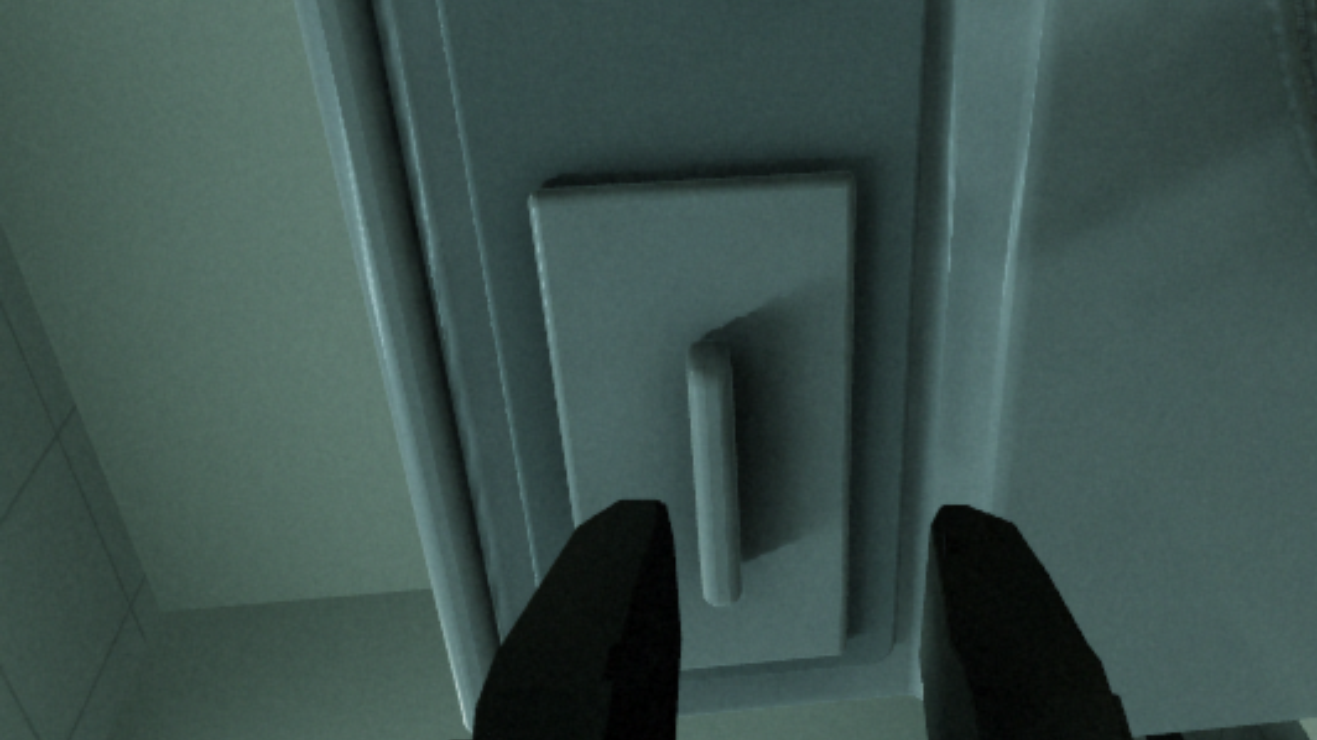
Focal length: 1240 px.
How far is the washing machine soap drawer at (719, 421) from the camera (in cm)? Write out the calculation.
Actual size ≈ 4.9 cm
Opposite edges: (562, 431), (851, 414)
Size in the image = √((851 − 562)² + (431 − 414)²) = 289 px
Depth = focal length × actual size / size in the image = 1240 × 4.9 / 289 = 21.0 cm
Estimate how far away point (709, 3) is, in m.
0.173
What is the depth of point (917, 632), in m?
0.252
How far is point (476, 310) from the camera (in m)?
0.199
